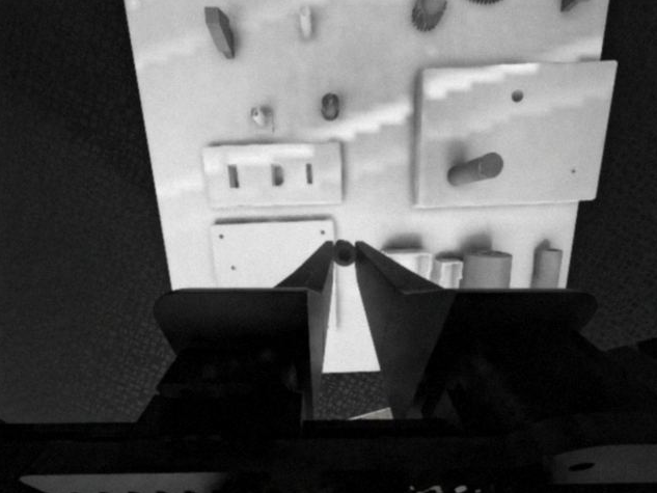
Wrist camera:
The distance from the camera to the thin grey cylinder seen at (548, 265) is 18.1 cm.
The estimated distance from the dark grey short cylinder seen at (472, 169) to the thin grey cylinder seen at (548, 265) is 12.7 cm.
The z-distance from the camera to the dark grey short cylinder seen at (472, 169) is 13.9 cm.
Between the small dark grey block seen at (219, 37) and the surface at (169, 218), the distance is 14.8 cm.
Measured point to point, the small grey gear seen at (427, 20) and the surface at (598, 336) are 34.6 cm apart.
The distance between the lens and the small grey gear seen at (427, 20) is 15.4 cm.
